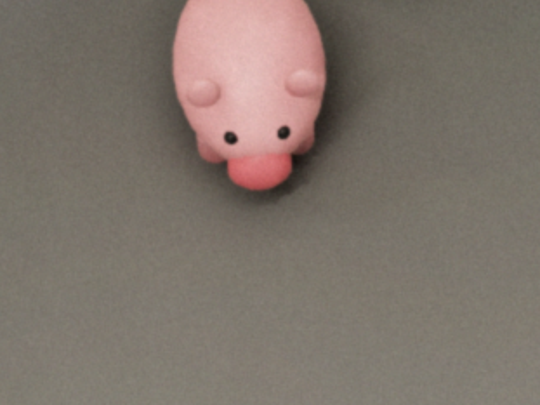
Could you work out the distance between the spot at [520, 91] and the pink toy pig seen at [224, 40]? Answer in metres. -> 0.065 m
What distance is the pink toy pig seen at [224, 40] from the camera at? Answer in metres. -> 0.862 m
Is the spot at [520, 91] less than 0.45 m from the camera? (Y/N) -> N
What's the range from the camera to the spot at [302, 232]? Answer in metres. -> 0.877 m
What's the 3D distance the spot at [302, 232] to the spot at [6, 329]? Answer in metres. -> 0.062 m
